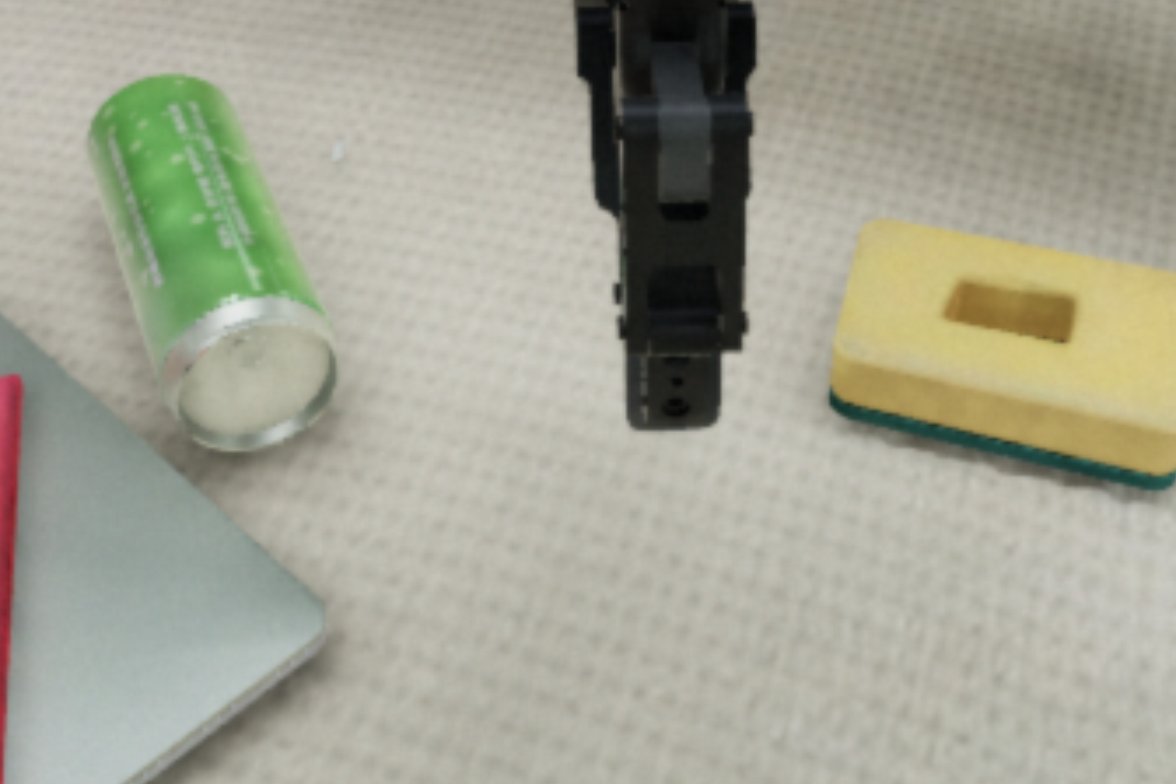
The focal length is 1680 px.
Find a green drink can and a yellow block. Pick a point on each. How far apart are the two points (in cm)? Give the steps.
Green drink can: pixel (225, 334), depth: about 49.6 cm
Yellow block: pixel (911, 344), depth: about 52.1 cm
Difference in the image plane: about 20.7 cm
Depth difference = 52.1 - 49.6 = 2.5 cm
Total distance = sqrt(difference in the image plane^2 + depth difference^2) = sqrt(20.7^2 + 2.5^2) = 20.9 cm
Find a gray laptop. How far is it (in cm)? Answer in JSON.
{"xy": [194, 621], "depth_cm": 46.4}
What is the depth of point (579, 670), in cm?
46.7
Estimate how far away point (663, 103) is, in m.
0.321
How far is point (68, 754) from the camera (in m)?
0.433
